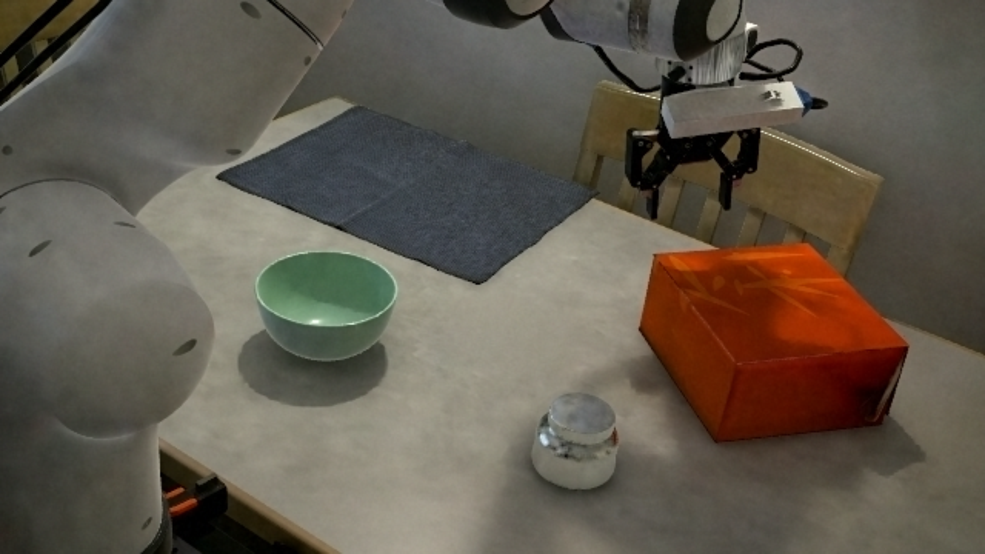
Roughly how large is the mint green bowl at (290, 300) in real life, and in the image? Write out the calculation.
Real size ≈ 14.2 cm
Opposite edges: (257, 305), (395, 305)
Size in the image = 395 - 257 = 138 px
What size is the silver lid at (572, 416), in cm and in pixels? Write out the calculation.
Real size ≈ 6.2 cm
Opposite edges: (549, 412), (614, 425)
Size in the image = √((614 - 549)² + (425 - 412)²) = 66 px
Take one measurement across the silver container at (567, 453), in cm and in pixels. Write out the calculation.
Real size ≈ 8.1 cm
Opposite edges: (532, 445), (615, 464)
Size in the image = √((615 - 532)² + (464 - 445)²) = 85 px
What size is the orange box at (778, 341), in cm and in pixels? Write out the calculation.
Real size ≈ 26.1 cm
Opposite edges: (652, 350), (896, 333)
Size in the image = √((896 - 652)² + (350 - 333)²) = 245 px
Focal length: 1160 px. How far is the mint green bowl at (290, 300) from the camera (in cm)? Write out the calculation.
Depth = focal length × real size / size in the image = 1160 × 14.2 / 138 = 119.4 cm
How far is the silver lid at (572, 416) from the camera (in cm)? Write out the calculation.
Depth = focal length × real size / size in the image = 1160 × 6.2 / 66 = 109.0 cm
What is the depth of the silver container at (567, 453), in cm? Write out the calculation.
Depth = focal length × real size / size in the image = 1160 × 8.1 / 85 = 110.5 cm
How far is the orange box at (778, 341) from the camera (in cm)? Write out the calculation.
Depth = focal length × real size / size in the image = 1160 × 26.1 / 245 = 123.6 cm
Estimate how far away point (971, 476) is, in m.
1.186
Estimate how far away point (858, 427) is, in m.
1.235
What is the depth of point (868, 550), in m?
1.078
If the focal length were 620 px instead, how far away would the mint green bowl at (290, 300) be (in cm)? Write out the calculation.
Depth = focal length × real size / size in the image = 620 × 14.2 / 138 = 63.8 cm
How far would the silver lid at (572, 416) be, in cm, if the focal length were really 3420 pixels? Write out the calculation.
Depth = focal length × real size / size in the image = 3420 × 6.2 / 66 = 321.3 cm
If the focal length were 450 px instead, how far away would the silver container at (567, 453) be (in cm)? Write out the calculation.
Depth = focal length × real size / size in the image = 450 × 8.1 / 85 = 42.9 cm
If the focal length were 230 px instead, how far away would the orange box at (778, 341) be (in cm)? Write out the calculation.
Depth = focal length × real size / size in the image = 230 × 26.1 / 245 = 24.5 cm
